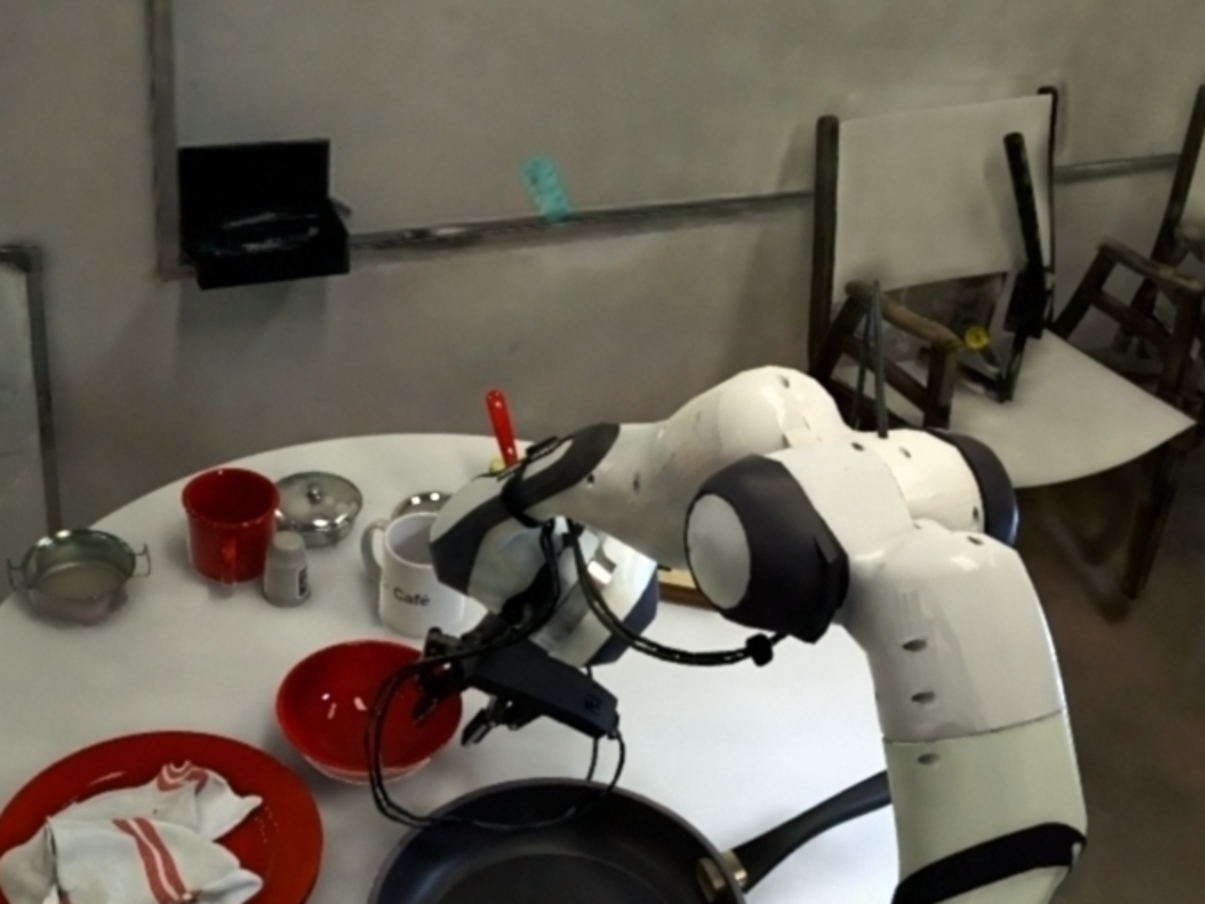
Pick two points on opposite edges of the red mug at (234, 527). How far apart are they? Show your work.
Real size: about 8.1 cm
Edge pixels: (187, 527), (274, 527)
Apparent size = 274 - 187 = 87 px
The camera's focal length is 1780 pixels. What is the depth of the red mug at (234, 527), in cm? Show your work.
Depth = focal length * real size / apparent size = 1780 * 8.1 / 87 = 165.7 cm
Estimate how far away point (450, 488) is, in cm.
193.9
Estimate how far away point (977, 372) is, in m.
2.977
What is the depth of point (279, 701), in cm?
157.9
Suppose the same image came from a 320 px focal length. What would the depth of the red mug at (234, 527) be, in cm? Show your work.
Depth = focal length * real size / apparent size = 320 * 8.1 / 87 = 29.8 cm
